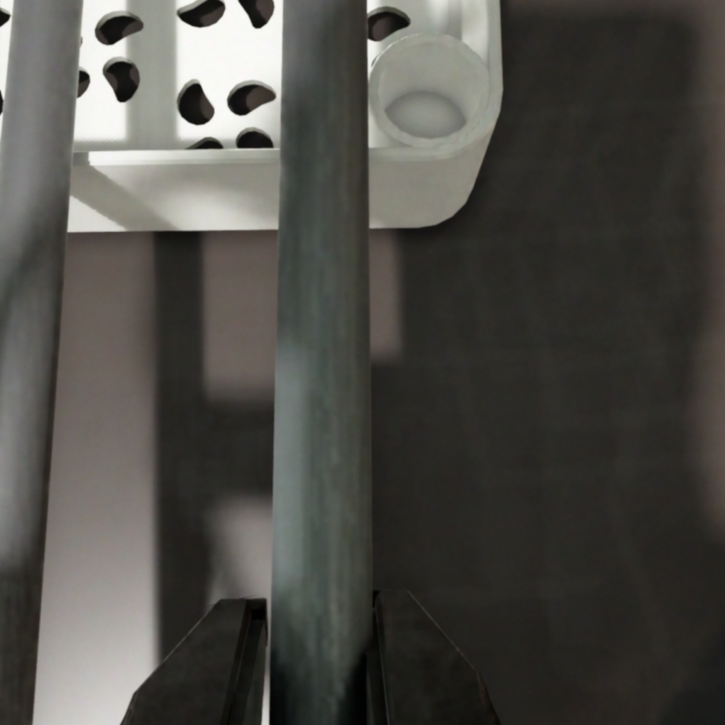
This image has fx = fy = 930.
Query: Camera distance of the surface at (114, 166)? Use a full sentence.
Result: The range from the camera to the surface at (114, 166) is 126 millimeters.
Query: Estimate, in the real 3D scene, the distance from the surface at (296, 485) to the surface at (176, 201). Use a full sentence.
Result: The distance of the surface at (296, 485) from the surface at (176, 201) is about 73 millimeters.
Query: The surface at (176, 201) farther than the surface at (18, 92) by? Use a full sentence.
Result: The depth of the surface at (176, 201) exceeds that of the surface at (18, 92) by 24 millimeters.
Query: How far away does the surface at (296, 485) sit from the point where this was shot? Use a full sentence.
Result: The z-distance from the camera to the surface at (296, 485) is 82 millimeters.
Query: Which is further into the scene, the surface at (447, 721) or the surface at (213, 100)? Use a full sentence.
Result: Between the surface at (447, 721) and the surface at (213, 100), the more distant from the lens is the surface at (213, 100).
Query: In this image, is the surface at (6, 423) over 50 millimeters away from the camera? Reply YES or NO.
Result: YES.
